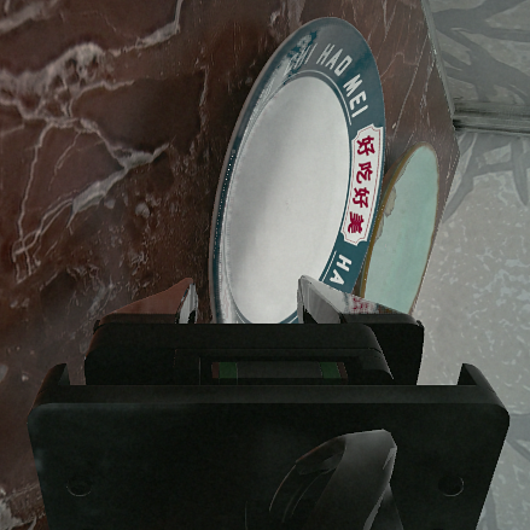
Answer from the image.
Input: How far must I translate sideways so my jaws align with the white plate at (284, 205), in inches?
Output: right: 1
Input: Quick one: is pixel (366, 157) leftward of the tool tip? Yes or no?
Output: no
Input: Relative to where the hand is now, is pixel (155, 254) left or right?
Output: left
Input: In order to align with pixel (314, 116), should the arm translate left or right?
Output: right
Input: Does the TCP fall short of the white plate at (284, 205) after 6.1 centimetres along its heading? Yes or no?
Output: yes
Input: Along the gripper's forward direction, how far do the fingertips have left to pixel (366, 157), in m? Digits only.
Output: 0.17
